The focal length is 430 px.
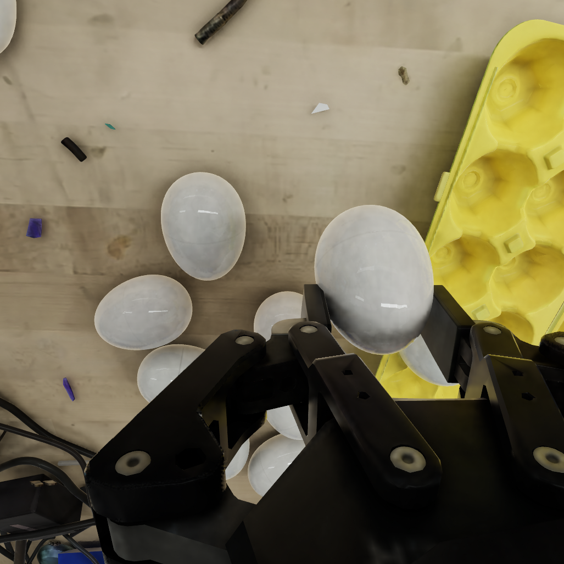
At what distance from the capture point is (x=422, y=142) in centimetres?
23.7

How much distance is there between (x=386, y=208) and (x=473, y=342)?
6.5cm

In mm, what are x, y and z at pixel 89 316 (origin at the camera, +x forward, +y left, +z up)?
(302, 132, -24)

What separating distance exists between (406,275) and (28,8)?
0.22 meters

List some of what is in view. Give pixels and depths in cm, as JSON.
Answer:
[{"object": "loose white egg", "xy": [197, 199], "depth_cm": 21.5}]

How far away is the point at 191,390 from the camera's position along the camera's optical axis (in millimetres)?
97

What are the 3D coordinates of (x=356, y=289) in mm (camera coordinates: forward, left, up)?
(145, -25, -3)

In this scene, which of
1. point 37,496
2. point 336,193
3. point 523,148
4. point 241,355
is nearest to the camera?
point 241,355

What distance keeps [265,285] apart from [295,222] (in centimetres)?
5.0

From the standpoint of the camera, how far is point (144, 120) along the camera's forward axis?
236 mm

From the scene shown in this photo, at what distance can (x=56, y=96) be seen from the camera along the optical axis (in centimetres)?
23.1

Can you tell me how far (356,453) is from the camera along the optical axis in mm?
78

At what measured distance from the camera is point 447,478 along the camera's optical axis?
2.95 inches

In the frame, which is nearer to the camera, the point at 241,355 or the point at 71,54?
the point at 241,355

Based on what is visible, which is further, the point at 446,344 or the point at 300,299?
the point at 300,299

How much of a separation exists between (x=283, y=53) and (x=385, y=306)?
149mm

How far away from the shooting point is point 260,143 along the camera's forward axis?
240mm

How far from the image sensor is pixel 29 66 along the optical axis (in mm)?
224
